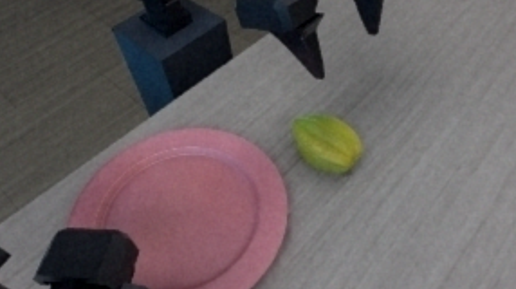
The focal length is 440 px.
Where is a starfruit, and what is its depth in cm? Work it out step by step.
Pixel: (320, 138)
Opposite edges: (295, 144), (360, 144)
Span in pixels = 360 - 295 = 65 px
Real span ~ 7.7 cm
Depth = focal length * real span / span in pixels = 440 * 7.7 / 65 = 52.1 cm
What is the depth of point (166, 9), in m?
0.691
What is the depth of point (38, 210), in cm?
52.0
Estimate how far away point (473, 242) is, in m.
0.469
